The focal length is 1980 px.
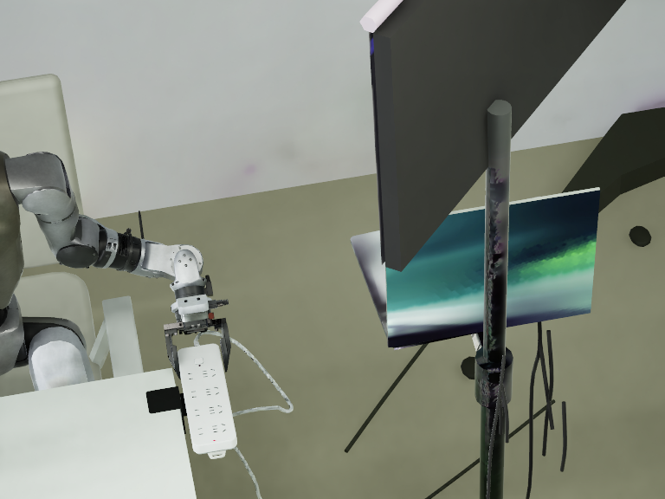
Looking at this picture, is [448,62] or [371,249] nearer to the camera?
[448,62]

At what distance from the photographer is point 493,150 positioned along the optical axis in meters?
2.70

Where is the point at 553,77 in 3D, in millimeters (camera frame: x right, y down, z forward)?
(317, -246, 2828)

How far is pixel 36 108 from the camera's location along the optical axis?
11.513 ft

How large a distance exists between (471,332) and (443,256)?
0.589 feet

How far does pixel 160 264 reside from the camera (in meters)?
3.17

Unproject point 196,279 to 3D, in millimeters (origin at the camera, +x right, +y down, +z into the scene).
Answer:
(-218, 48, 3163)

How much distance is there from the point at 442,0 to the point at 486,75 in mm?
213

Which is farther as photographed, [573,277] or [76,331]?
[76,331]

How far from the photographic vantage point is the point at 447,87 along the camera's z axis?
8.299 ft

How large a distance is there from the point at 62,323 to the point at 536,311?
0.78m

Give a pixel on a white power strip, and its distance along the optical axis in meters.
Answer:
(201, 364), 3.150 meters

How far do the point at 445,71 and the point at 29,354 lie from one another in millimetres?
1035

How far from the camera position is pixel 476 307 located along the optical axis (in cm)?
299.7

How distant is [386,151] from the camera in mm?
2463

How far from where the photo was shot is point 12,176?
2.92m

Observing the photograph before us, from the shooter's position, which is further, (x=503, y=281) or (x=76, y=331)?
(x=76, y=331)

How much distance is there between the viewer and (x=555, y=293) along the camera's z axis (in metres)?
3.01
